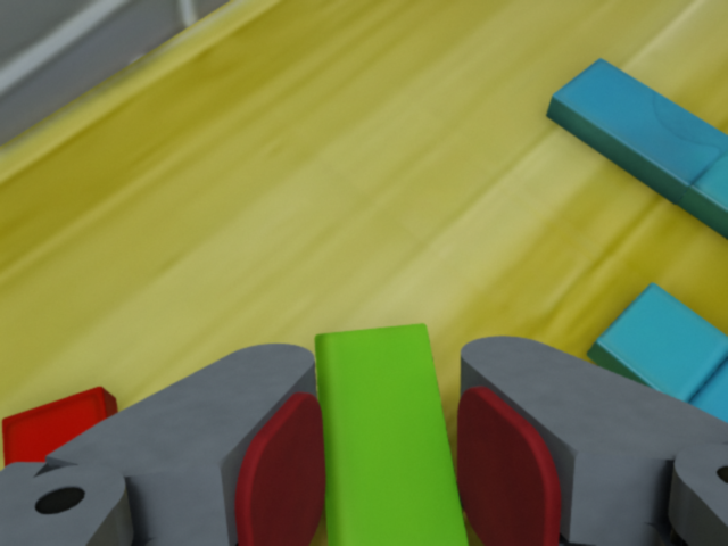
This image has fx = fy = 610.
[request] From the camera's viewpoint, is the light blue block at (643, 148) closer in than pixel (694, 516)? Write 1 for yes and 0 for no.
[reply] 0
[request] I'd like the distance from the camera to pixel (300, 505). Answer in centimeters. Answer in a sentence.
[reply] Pixel (300, 505) is at a depth of 11.3 cm.
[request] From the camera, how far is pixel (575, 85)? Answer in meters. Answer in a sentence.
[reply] Relative to the camera, pixel (575, 85) sits at a depth of 0.227 m.
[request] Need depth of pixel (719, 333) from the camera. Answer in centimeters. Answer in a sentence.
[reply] In camera coordinates, pixel (719, 333) has a depth of 17.7 cm.
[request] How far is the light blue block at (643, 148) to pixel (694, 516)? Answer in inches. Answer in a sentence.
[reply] The distance from the light blue block at (643, 148) to pixel (694, 516) is 6.4 in.
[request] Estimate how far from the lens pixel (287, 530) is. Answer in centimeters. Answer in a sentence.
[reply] Pixel (287, 530) is at a depth of 10.8 cm.
